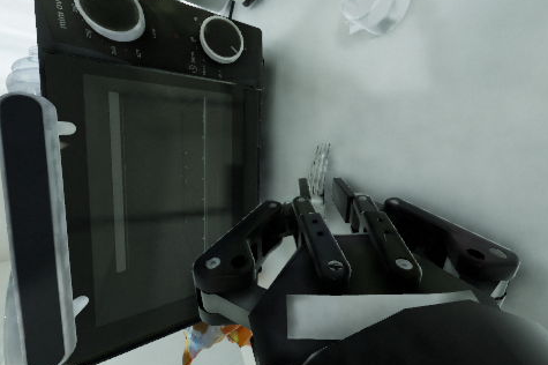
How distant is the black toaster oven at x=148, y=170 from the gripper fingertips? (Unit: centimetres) 17.2
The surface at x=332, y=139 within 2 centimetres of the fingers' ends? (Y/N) N
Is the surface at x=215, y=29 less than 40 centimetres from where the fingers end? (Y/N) Y
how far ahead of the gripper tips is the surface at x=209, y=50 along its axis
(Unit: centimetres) 6.6
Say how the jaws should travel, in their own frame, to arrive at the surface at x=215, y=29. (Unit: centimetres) left 9.9, up 14.4 and forward 7.4
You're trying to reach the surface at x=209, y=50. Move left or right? left
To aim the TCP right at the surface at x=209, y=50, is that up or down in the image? up
